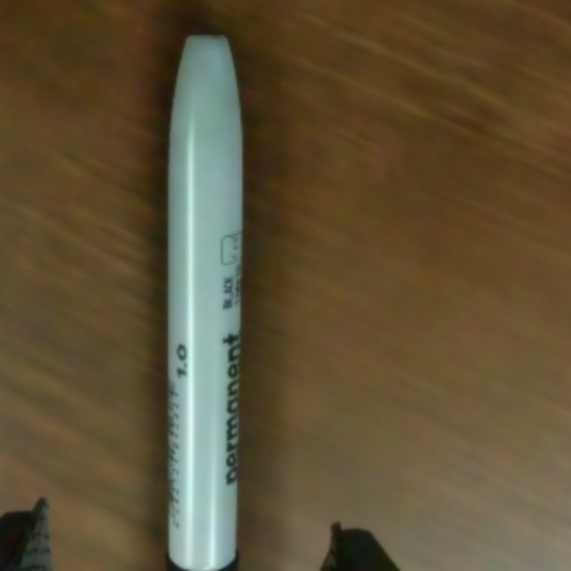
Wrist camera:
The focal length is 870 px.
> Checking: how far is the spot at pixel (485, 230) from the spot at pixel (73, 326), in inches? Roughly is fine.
3 inches.
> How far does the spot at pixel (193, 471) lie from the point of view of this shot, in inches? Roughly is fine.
6 inches.
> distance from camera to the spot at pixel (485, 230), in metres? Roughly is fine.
0.15 metres.
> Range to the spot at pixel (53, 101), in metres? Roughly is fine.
0.14 metres.
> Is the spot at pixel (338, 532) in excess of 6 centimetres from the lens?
Yep.
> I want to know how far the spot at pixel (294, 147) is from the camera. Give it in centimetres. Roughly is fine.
14 centimetres.
